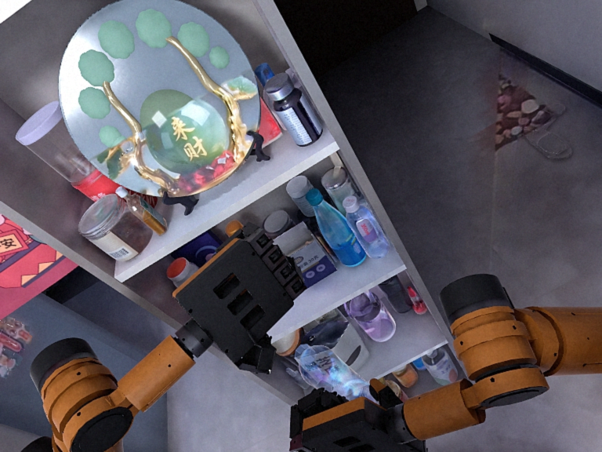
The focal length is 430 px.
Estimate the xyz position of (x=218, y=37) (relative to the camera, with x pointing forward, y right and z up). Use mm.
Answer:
(642, -123, 280)

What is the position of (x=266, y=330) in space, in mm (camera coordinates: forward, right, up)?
(606, -49, -146)

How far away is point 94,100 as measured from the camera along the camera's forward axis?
64.6cm

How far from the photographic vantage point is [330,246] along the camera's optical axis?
954 millimetres

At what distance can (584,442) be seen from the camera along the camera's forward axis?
129.6 cm

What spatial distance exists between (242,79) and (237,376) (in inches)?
65.47

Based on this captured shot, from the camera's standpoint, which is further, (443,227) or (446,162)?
(446,162)

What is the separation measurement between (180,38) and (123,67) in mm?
95

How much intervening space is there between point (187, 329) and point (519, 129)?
208.2 centimetres

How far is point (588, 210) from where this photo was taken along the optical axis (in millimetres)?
1721

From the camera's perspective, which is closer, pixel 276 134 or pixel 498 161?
pixel 276 134

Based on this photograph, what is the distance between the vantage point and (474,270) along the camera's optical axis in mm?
1794

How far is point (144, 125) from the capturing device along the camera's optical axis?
0.67 meters

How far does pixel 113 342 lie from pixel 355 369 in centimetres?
128.5

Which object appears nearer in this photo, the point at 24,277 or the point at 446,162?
the point at 24,277

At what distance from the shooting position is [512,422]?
55.58 inches

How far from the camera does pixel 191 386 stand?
212.2 centimetres
